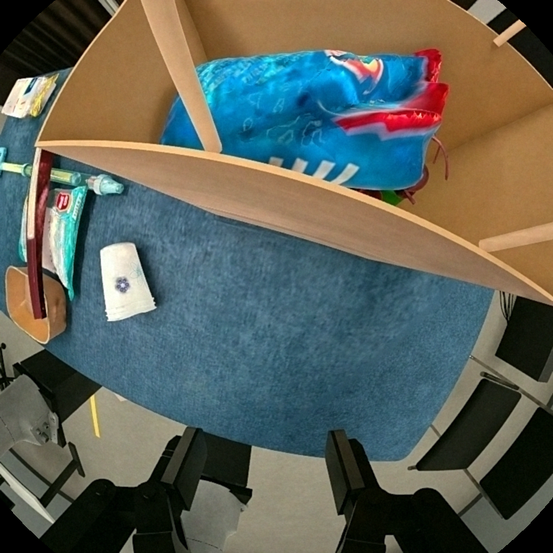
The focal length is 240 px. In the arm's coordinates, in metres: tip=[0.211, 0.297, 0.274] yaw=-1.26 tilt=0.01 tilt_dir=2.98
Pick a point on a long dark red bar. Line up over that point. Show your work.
Long dark red bar: pixel (32, 225)
Going straight down, the gripper lands at: (273, 312)
Gap right in the image: about -0.384 m
Gap up in the image: about 0.140 m
Image right, in the arm's axes = (cos(yaw), sin(yaw)) = (cos(-1.26), sin(-1.26)) = (0.306, -0.952)
Image up, in the arm's axes = (-sin(yaw), cos(yaw)) = (0.952, 0.306)
Move = gap right * image right + gap up * image up = -0.384 * (0.306, -0.952) + 0.140 * (0.952, 0.306) = (0.016, 0.408) m
Goal = tip + move = (0.211, 0.297) + (0.016, 0.408) = (0.227, 0.705) m
Length of the move = sqrt(0.016^2 + 0.408^2) = 0.408 m
Lined up already (within 0.02 m)? 0.408 >= 0.02, so no
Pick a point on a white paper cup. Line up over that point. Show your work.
White paper cup: pixel (118, 289)
Going straight down, the gripper lands at: (273, 312)
Gap right in the image: about -0.186 m
Gap up in the image: about 0.041 m
Image right, in the arm's axes = (cos(yaw), sin(yaw)) = (cos(-1.26), sin(-1.26)) = (0.306, -0.952)
Image up, in the arm's axes = (-sin(yaw), cos(yaw)) = (0.952, 0.306)
Move = gap right * image right + gap up * image up = -0.186 * (0.306, -0.952) + 0.041 * (0.952, 0.306) = (-0.018, 0.190) m
Goal = tip + move = (0.211, 0.297) + (-0.018, 0.190) = (0.193, 0.487) m
Length of the move = sqrt((-0.018)^2 + 0.190^2) = 0.191 m
Lined up already (within 0.02 m)? 0.191 >= 0.02, so no
